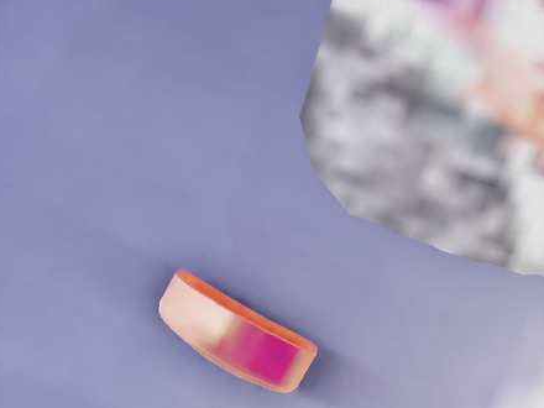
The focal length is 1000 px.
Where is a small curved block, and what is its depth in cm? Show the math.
Pixel: (246, 340)
Endpoints: (163, 296), (303, 375)
Size in pixels = sqrt((303 - 163)^2 + (375 - 296)^2) = 161 px
Physical size: about 3.3 cm
Distance from the camera = focal length * physical size / size in pixels = 1000 * 3.3 / 161 = 20.5 cm
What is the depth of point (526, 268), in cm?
21.2
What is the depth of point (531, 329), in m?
0.215
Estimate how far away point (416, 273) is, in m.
0.214
